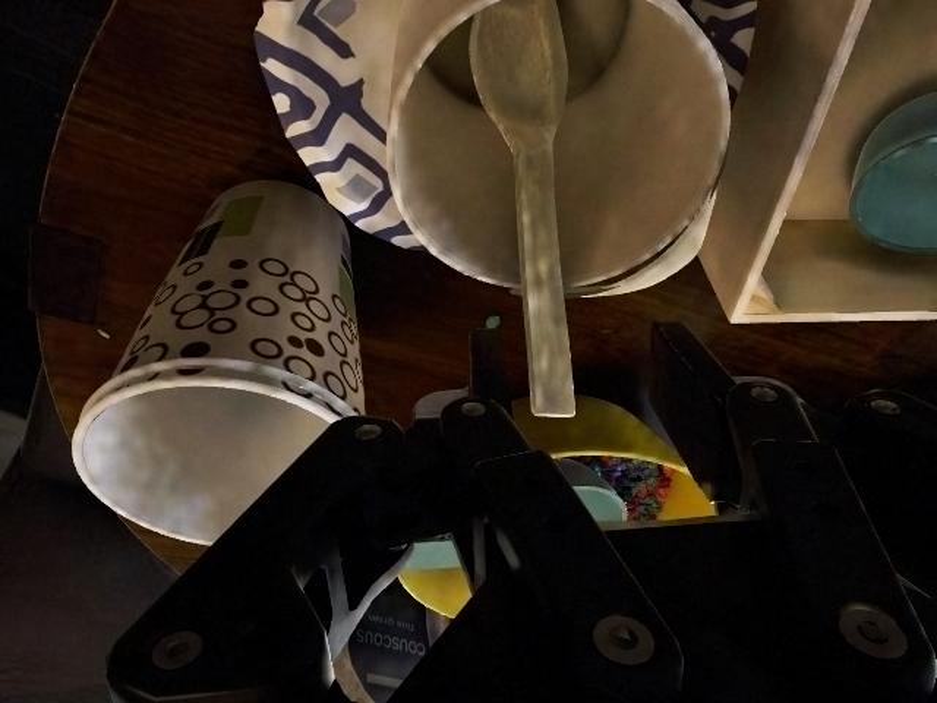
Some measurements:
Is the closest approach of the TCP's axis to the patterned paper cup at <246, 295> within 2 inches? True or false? False
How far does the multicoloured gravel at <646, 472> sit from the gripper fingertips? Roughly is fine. Approximately 9 inches
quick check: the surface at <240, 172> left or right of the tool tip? Left
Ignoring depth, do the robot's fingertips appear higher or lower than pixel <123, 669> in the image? Higher
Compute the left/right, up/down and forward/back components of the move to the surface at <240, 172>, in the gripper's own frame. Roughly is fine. Left 4 inches, up 1 inch, forward 5 inches
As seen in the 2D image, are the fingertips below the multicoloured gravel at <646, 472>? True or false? False
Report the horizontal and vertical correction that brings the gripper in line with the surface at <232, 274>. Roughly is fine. Left 4 inches, up 0 inches
